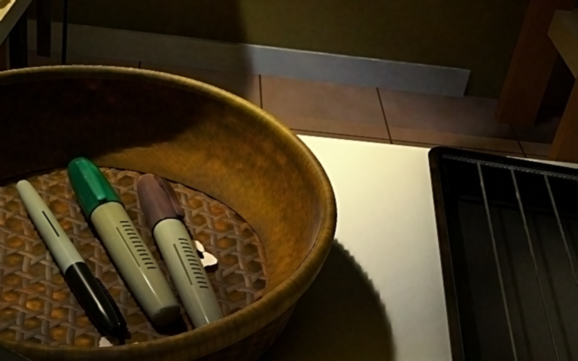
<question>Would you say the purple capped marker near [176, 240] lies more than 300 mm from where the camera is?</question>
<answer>Yes</answer>
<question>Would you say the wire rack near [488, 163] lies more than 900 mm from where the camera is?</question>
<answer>No</answer>
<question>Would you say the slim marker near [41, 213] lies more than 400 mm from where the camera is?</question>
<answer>Yes</answer>
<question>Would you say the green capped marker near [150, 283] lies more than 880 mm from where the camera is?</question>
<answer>No</answer>
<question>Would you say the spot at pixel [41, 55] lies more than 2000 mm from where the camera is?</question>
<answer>No</answer>
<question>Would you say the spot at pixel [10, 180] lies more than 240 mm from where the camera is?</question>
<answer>Yes</answer>
